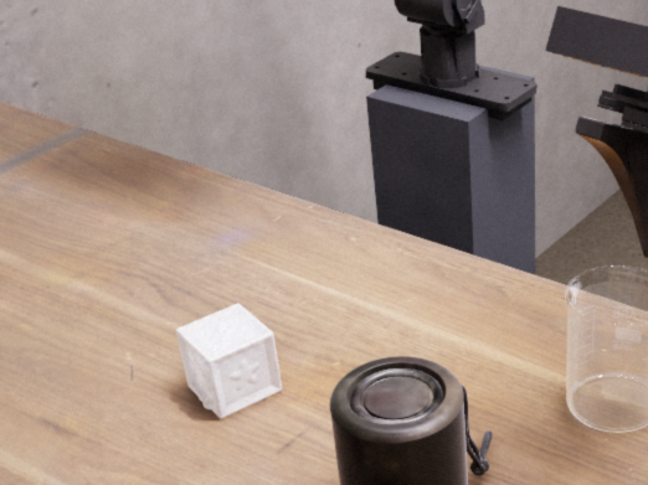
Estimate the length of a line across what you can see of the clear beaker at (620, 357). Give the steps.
True size: about 11.6 cm
Opposite edges: (620, 265), (620, 431)
Size in the image = 431 - 265 = 166 px
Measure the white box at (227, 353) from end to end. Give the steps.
True size: about 7.3 cm
Opposite edges: (211, 313), (249, 405)
Size in the image = sqrt((249 - 211)^2 + (405 - 313)^2) = 100 px
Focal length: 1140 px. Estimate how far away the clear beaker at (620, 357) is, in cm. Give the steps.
Distance from the camera = focal length * true size / size in the image = 1140 * 11.6 / 166 = 79.7 cm
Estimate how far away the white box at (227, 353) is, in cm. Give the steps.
Distance from the camera = focal length * true size / size in the image = 1140 * 7.3 / 100 = 83.2 cm
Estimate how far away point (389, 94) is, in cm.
130.7
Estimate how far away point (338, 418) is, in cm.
66.4
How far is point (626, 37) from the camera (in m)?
0.601
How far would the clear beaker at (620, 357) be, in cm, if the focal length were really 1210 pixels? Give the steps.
Distance from the camera = focal length * true size / size in the image = 1210 * 11.6 / 166 = 84.6 cm
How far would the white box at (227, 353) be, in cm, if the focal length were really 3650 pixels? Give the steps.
Distance from the camera = focal length * true size / size in the image = 3650 * 7.3 / 100 = 266.4 cm
